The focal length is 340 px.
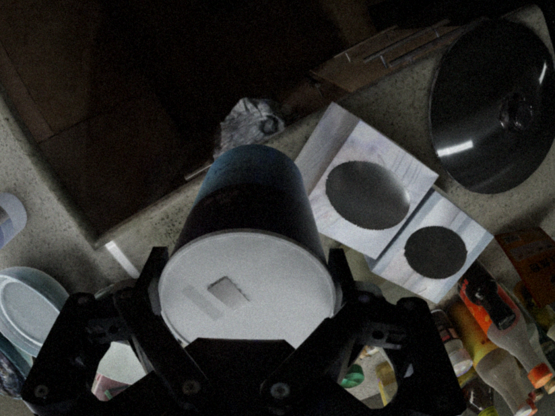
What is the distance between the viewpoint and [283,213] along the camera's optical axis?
0.537 feet

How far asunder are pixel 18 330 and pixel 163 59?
1023mm

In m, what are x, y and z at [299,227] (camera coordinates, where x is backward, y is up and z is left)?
(-0.161, -0.009, -0.010)

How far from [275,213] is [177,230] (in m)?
0.349

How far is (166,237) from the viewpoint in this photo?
0.481 m

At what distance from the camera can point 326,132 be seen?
1.202ft

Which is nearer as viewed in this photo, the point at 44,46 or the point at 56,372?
the point at 56,372

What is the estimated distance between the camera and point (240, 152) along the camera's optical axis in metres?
0.244

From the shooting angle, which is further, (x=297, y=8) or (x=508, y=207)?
(x=297, y=8)

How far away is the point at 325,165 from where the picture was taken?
1.034 ft

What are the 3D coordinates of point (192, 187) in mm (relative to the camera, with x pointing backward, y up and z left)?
(-453, 27, 114)

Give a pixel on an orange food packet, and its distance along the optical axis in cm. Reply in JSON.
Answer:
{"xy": [552, 265], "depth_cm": 42.2}

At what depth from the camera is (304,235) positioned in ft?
0.514

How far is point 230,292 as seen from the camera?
5.97 inches

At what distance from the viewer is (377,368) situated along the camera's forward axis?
0.623 metres

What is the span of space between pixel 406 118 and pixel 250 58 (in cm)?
89.2

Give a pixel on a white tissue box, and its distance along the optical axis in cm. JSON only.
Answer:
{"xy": [353, 203], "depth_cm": 32.8}

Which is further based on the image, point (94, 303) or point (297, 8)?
point (297, 8)

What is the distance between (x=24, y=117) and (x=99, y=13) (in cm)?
68.7
